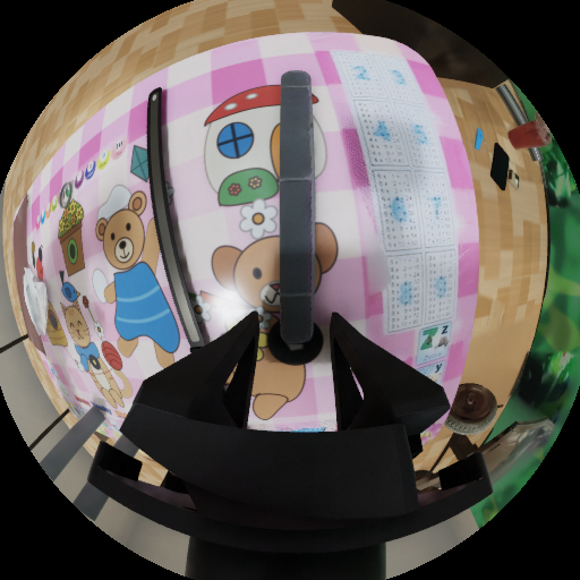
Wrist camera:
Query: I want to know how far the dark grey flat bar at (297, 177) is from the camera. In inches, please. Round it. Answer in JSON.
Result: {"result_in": 4}
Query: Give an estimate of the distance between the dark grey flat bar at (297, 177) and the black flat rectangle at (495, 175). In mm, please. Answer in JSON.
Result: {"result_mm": 670}
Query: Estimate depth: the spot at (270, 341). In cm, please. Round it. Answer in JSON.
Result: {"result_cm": 13}
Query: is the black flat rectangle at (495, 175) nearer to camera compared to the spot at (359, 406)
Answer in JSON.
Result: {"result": false}
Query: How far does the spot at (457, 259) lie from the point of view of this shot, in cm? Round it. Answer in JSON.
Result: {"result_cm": 11}
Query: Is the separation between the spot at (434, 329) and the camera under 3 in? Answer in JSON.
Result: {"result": false}
